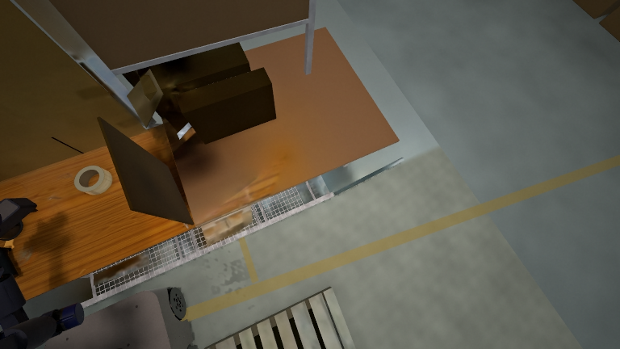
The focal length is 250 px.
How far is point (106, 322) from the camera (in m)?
1.251
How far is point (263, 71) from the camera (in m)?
0.991
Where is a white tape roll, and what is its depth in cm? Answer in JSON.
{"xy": [82, 182], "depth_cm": 101.8}
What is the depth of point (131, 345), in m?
1.224
